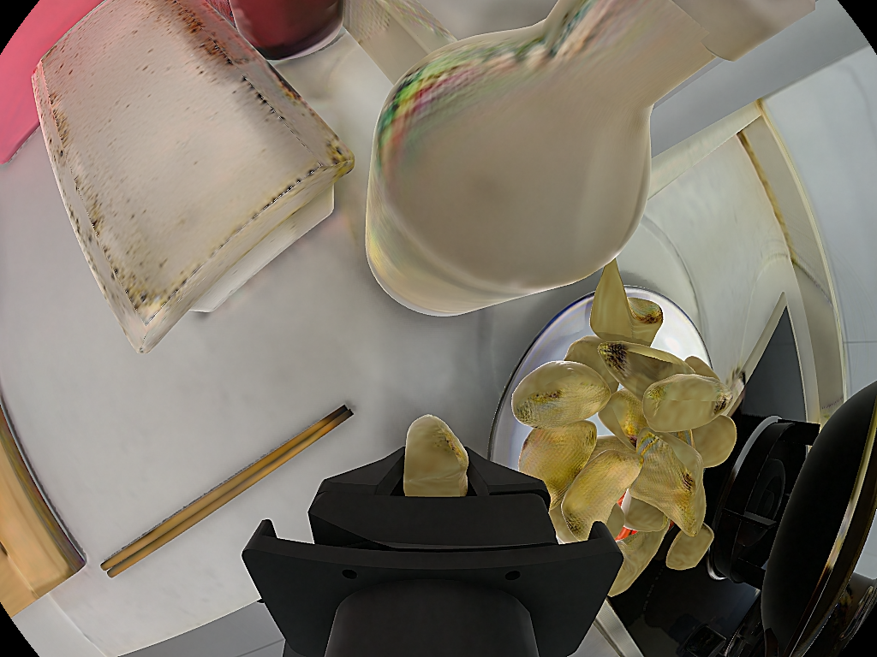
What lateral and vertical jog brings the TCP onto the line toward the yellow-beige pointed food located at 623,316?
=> Right: 107 millimeters, up: 71 millimeters.
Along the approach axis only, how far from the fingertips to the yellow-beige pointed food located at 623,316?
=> 23 millimeters.
